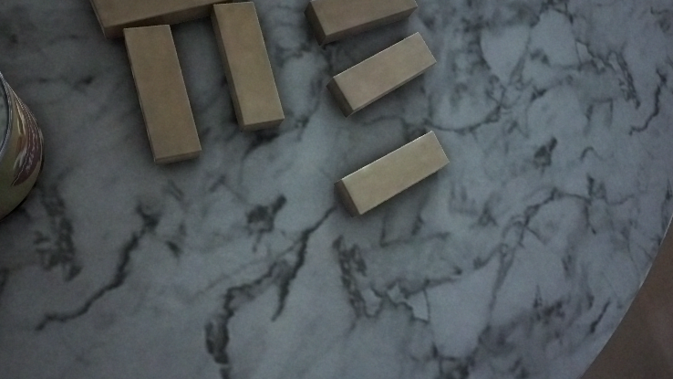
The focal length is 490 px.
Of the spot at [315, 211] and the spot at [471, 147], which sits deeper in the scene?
spot at [471, 147]
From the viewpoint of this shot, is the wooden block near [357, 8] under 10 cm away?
no
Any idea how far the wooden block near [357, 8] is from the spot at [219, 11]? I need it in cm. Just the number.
9.0
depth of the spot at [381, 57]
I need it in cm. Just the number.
32.1
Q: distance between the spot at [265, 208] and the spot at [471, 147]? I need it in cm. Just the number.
15.6
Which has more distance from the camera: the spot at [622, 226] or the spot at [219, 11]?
spot at [622, 226]
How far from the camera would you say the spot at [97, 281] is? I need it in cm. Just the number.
25.7
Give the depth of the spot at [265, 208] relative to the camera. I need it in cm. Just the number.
29.4
